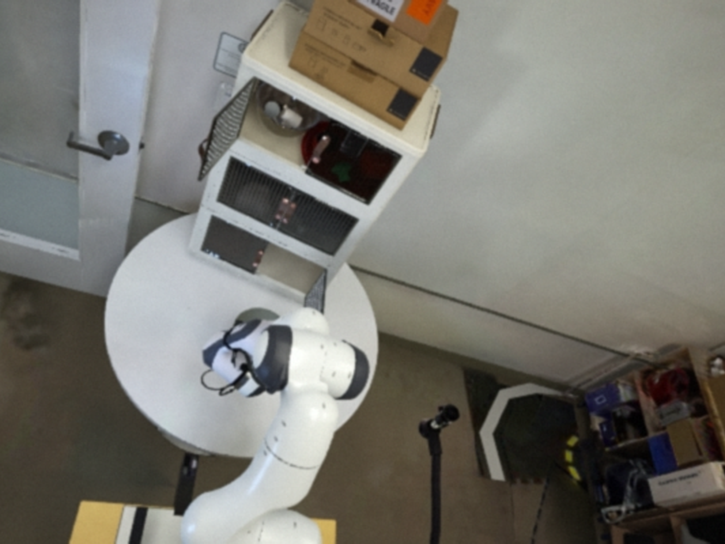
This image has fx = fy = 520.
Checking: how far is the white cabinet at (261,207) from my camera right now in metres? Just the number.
1.54
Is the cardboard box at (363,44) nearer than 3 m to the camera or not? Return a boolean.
True
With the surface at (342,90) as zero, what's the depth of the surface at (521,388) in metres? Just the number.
1.83
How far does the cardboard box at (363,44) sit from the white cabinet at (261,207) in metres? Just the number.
0.59
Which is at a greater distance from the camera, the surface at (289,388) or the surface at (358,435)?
surface at (358,435)
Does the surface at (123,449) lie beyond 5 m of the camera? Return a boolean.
False
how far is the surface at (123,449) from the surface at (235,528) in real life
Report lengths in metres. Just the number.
1.40
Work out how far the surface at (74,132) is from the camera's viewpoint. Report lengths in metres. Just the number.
1.54
